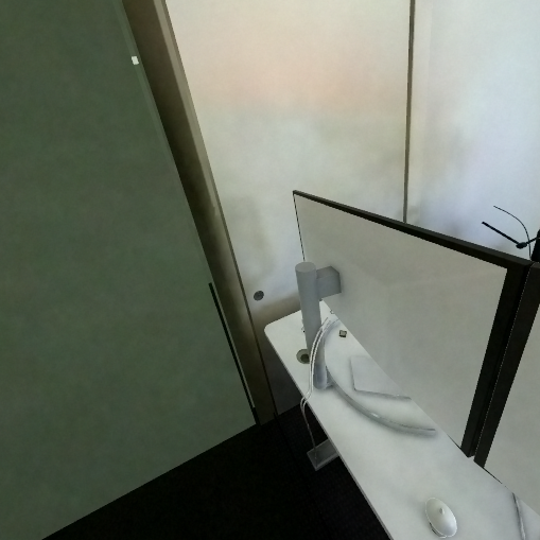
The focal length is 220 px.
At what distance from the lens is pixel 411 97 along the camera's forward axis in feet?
3.535

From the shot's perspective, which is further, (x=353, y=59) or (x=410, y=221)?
(x=410, y=221)

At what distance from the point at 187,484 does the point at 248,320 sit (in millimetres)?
1010

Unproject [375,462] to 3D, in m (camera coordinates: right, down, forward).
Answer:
(0.230, 0.435, 0.598)

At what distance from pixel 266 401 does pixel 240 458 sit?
33.4 cm

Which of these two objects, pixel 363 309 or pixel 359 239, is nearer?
pixel 359 239

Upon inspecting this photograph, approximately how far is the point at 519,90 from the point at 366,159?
1.077 m

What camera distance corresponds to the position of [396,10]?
0.910 meters

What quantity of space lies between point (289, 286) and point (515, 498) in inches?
33.49

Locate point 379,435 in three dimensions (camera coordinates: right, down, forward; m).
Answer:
(0.260, 0.404, 0.641)

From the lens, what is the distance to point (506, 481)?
388mm

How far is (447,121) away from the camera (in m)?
1.229

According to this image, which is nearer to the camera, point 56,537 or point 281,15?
point 281,15

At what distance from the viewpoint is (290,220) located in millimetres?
1067

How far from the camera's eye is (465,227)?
5.365 ft

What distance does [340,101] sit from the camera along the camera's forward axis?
0.953m

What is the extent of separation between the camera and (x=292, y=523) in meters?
1.176

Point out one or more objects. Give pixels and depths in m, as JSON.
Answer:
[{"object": "monitor", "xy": [413, 325], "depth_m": 0.401}]
